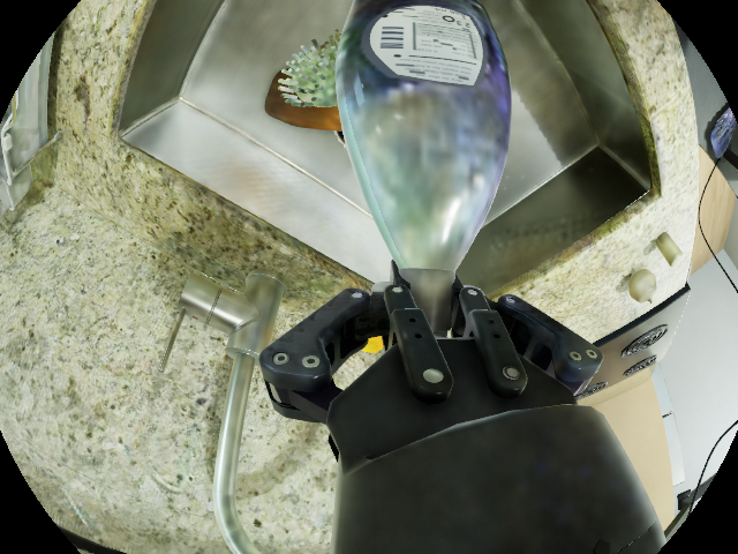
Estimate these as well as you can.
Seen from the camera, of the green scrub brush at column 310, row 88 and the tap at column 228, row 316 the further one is the tap.
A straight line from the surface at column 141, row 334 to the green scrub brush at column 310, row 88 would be 0.312 m long.
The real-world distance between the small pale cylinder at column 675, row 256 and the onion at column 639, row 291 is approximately 0.089 m.
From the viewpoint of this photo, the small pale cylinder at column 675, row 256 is 0.205 m away.
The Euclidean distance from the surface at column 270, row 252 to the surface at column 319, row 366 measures 0.247 m.
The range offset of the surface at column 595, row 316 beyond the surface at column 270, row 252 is 0.097 m.
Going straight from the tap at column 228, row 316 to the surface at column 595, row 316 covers 0.597 m.
